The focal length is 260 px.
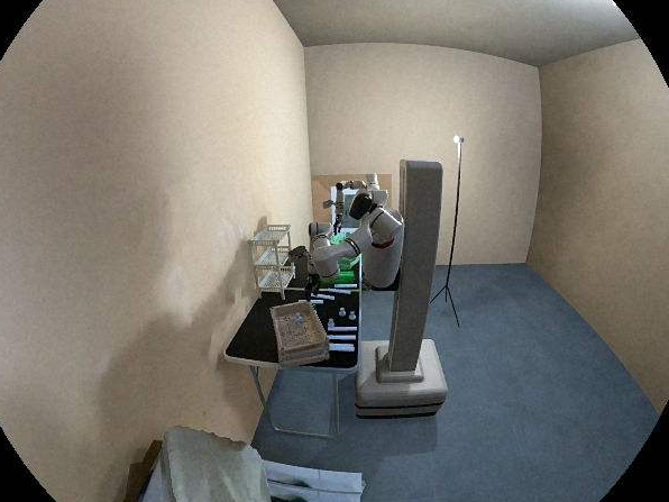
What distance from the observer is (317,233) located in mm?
945

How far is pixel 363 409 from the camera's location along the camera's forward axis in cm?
131.2

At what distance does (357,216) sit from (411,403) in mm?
1103

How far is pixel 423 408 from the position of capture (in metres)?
1.28

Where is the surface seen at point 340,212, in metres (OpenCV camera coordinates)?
(0.041, -0.251, 1.688)

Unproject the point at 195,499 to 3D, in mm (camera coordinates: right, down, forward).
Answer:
(-276, 512, 296)

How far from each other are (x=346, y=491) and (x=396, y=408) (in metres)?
1.00

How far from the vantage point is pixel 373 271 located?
1.08 m

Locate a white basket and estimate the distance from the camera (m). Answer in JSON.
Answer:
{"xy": [262, 237], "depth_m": 1.449}

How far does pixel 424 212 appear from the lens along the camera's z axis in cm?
100.1

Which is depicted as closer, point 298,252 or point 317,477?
point 317,477

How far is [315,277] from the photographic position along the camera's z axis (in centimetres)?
107.5

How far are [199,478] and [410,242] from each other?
3.514ft

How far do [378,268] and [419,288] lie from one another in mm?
241

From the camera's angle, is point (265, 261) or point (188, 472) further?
point (265, 261)

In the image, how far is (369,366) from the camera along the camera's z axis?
1470 mm

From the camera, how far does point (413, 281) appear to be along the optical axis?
1.13 m

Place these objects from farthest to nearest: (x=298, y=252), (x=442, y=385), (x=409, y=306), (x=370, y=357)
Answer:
(x=370, y=357)
(x=442, y=385)
(x=409, y=306)
(x=298, y=252)
